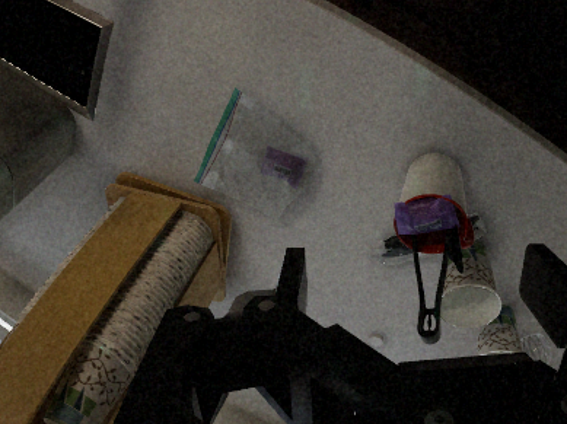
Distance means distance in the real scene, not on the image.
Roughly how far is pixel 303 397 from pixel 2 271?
1.35 metres

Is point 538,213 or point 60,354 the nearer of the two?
point 60,354

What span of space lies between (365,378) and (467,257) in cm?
57.3

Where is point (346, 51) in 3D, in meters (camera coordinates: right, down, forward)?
(0.073, -0.195, 0.532)

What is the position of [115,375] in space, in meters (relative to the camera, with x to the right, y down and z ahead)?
(-0.208, 0.197, 0.516)

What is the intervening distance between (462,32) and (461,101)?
1.150ft

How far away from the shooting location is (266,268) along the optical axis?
0.80 m

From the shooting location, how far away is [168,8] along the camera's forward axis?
564mm

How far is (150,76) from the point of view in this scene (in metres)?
0.64

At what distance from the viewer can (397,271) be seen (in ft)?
2.35

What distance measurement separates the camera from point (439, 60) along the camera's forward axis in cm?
56.7

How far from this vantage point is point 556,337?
12.3 centimetres

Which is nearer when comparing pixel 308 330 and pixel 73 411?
pixel 308 330

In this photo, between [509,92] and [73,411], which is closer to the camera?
[73,411]

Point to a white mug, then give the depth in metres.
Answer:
(442, 178), 0.518 metres

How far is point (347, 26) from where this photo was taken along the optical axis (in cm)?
51.3

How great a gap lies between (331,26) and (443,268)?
12.34 inches

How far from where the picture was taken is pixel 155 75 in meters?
0.63
